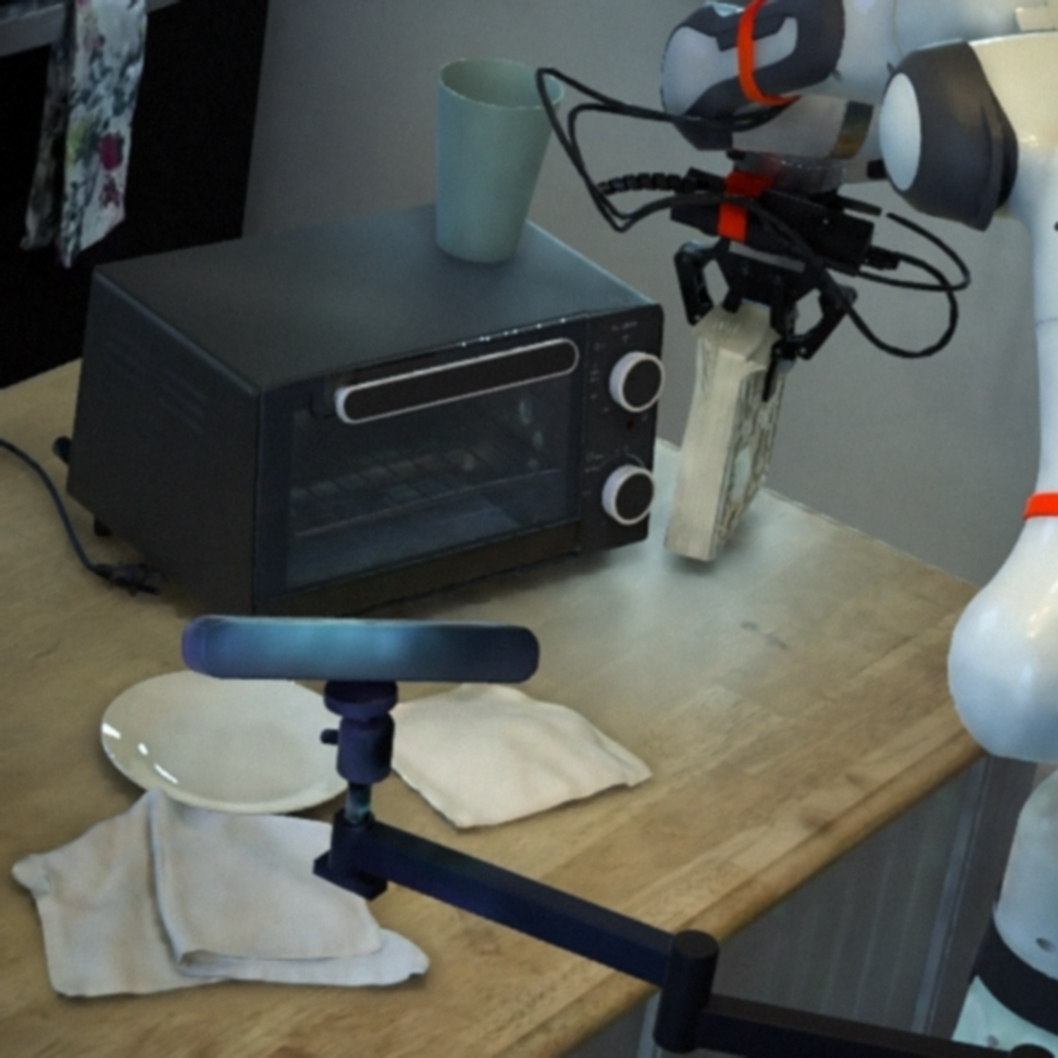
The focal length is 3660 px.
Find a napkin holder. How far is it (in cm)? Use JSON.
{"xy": [752, 405], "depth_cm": 268.2}
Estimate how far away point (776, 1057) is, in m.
1.754
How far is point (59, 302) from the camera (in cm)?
410.6
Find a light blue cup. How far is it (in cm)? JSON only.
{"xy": [485, 101], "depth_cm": 265.9}
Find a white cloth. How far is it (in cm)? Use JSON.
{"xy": [112, 932], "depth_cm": 218.9}
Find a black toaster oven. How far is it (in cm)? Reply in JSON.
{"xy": [366, 366], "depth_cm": 246.9}
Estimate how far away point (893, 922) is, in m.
2.695
